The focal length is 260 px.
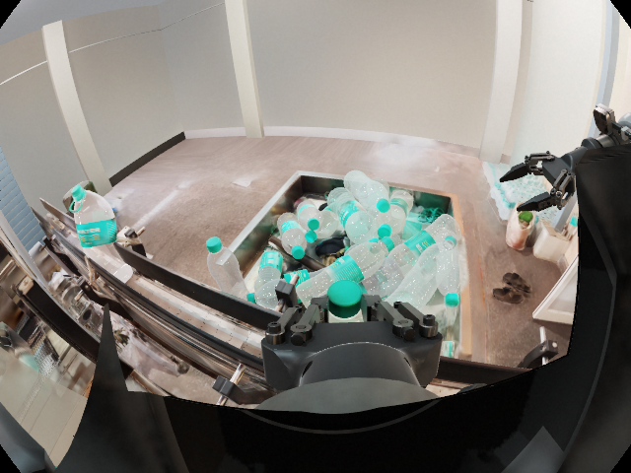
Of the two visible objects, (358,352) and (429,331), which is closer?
(358,352)

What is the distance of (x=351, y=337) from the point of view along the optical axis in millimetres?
124

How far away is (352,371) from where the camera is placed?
73 mm

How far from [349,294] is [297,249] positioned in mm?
421

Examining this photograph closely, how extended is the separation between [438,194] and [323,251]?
0.422 metres

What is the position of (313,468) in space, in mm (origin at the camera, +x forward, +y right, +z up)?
(13, 0, -16)

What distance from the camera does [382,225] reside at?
0.557 m

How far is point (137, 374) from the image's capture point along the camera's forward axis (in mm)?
545

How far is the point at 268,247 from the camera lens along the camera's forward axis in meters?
0.774

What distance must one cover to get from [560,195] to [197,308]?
2.421 feet

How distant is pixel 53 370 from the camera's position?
492 millimetres

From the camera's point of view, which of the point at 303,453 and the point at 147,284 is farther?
the point at 147,284

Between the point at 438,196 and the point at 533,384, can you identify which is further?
the point at 438,196

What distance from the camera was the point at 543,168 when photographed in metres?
0.304

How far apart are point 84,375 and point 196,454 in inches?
38.42

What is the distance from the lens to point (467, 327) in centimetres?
42.4

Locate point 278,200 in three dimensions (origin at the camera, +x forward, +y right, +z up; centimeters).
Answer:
(82.5, -11.9, 11.5)
